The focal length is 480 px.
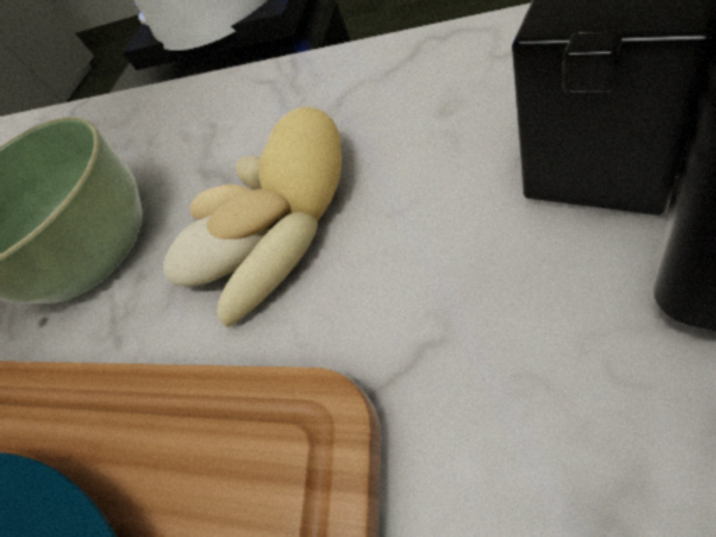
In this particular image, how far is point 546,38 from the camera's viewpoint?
0.151 metres

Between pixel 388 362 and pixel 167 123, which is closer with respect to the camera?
pixel 388 362

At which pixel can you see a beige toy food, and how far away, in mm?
[292,188], 231 mm

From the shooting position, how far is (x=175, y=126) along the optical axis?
1.172ft

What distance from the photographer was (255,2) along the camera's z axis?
0.392 meters

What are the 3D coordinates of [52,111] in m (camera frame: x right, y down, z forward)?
(-0.287, -0.148, 0.447)

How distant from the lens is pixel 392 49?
0.318m

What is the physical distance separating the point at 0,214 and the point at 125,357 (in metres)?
0.153

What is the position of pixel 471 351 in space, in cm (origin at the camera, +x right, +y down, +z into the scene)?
(4.5, 3.3, 18.7)

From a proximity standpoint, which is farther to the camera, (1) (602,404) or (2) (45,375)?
(2) (45,375)

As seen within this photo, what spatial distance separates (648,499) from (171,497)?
16.3cm

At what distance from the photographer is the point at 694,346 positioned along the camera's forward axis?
0.163m

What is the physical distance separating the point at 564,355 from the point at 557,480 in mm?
43

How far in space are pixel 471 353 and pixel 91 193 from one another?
21.0 centimetres

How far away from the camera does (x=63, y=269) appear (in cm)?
25.5

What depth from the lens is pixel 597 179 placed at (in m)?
0.188

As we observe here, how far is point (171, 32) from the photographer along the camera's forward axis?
1.323 ft

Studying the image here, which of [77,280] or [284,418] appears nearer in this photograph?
[284,418]
